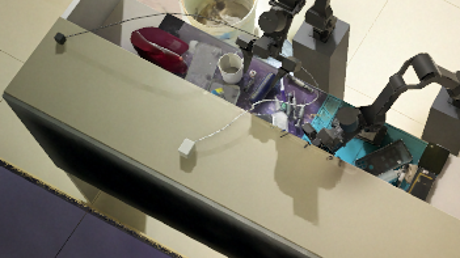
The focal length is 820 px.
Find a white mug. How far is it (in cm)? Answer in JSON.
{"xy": [226, 64], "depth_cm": 258.5}
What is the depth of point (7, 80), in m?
3.40
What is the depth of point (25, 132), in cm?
332.5
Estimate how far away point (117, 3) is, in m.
2.68
